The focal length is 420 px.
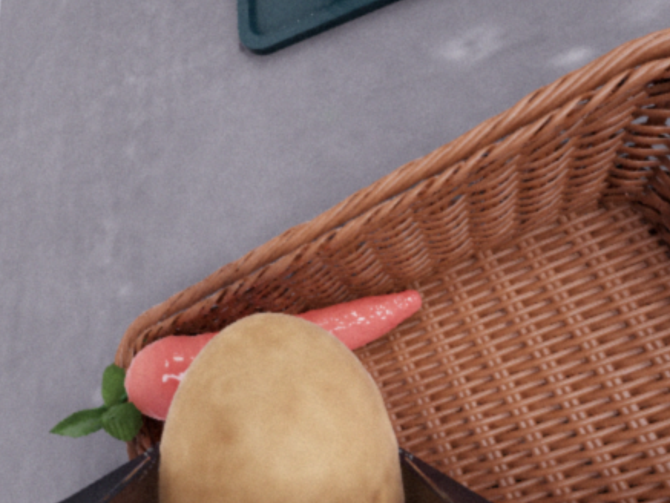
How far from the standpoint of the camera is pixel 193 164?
0.297 meters

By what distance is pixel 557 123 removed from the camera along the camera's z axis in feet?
0.508

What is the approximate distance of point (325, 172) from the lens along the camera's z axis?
257 millimetres

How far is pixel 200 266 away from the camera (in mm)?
281

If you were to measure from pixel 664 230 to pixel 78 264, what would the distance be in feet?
1.224

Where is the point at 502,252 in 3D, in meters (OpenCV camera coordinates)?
(0.075, 0.000, 0.205)

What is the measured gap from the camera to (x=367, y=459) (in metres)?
0.101

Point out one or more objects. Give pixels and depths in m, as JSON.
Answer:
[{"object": "yellowish-brown oval produce", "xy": [313, 422], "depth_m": 0.098}]

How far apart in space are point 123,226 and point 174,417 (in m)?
0.249

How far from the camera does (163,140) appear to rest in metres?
0.313

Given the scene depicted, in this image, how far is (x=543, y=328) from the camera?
0.635ft

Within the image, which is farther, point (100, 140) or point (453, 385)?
point (100, 140)

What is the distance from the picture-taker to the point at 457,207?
0.182 m

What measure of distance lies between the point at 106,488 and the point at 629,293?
19.8 centimetres

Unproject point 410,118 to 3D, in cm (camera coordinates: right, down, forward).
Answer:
(4.1, -7.5, 24.4)

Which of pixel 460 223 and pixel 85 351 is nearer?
pixel 460 223

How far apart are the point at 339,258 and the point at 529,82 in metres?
0.132

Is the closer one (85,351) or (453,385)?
(453,385)
